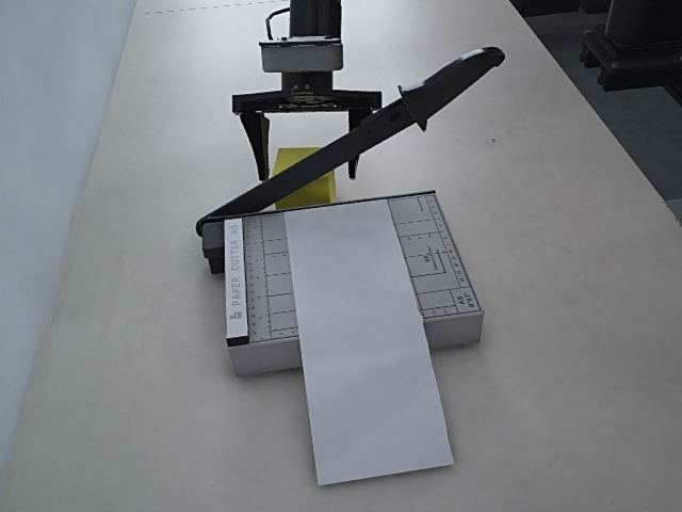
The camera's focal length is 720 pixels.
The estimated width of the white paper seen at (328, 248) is 10 centimeters.
